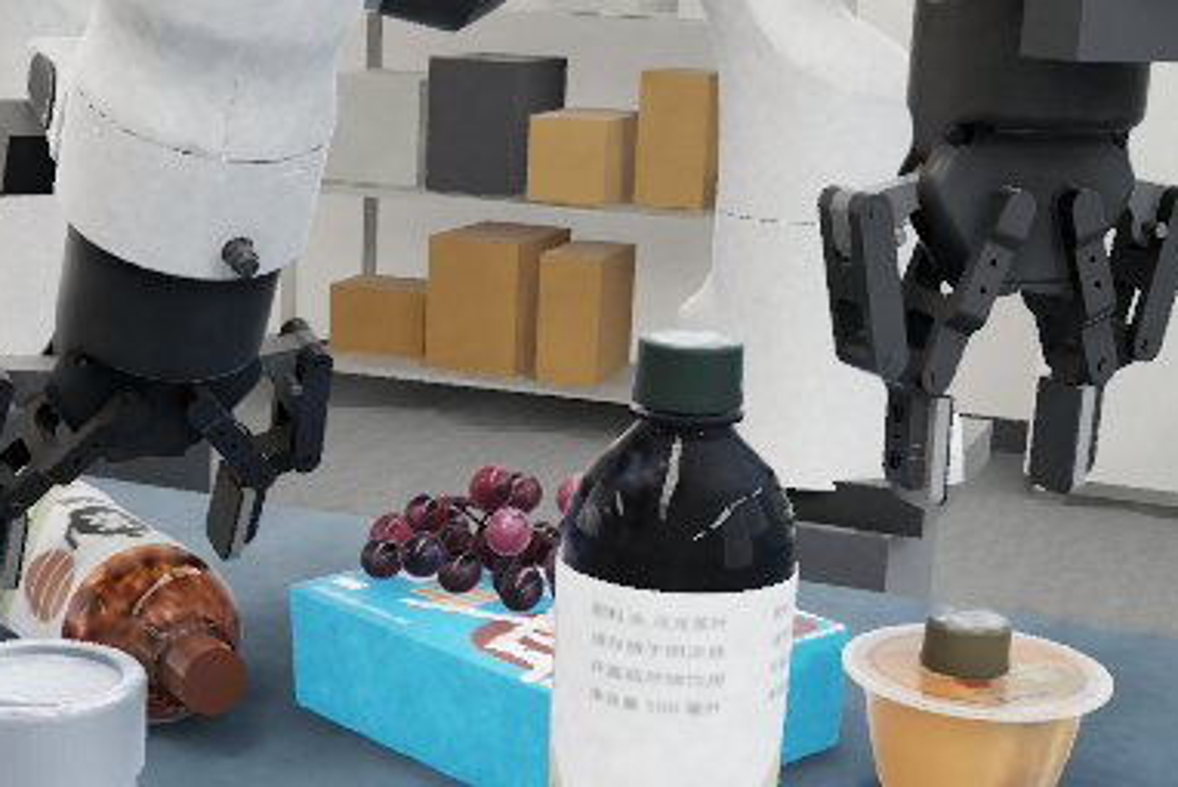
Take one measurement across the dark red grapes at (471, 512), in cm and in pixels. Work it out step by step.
Physical size ≈ 4.7 cm
Edges: (453, 592), (482, 469)
Apparent size = √((482 - 453)² + (592 - 469)²) = 126 px
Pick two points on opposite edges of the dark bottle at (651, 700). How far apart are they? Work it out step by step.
Physical size ≈ 6.6 cm
Edges: (552, 695), (786, 709)
Apparent size = √((786 - 552)² + (709 - 695)²) = 234 px
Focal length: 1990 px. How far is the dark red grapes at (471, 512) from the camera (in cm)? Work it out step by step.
Depth = focal length × physical size / apparent size = 1990 × 4.7 / 126 = 74.2 cm
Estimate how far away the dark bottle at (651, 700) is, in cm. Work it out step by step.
Depth = focal length × physical size / apparent size = 1990 × 6.6 / 234 = 56.1 cm
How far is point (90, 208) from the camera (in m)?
0.653
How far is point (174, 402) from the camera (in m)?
0.731
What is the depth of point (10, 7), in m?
1.198
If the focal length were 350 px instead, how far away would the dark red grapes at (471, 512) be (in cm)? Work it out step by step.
Depth = focal length × physical size / apparent size = 350 × 4.7 / 126 = 13.1 cm
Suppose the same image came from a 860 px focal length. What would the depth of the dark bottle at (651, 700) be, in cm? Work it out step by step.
Depth = focal length × physical size / apparent size = 860 × 6.6 / 234 = 24.3 cm
